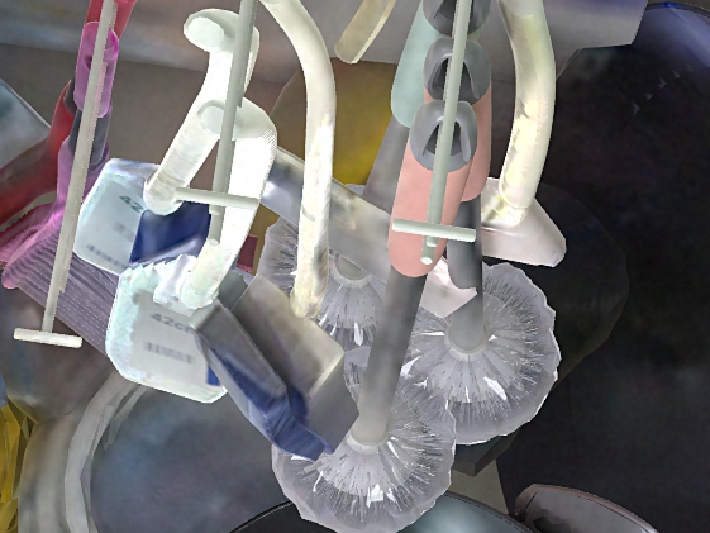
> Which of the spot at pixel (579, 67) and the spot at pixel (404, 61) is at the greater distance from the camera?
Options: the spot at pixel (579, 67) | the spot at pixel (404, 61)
the spot at pixel (579, 67)
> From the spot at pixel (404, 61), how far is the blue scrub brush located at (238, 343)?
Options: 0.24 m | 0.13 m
0.24 m
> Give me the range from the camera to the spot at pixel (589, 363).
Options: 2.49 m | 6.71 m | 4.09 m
2.49 m
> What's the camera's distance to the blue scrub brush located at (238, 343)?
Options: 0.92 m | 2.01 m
2.01 m
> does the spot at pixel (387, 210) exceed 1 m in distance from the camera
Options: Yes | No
Yes
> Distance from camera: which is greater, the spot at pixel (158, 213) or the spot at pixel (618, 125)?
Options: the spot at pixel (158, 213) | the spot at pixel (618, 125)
the spot at pixel (618, 125)
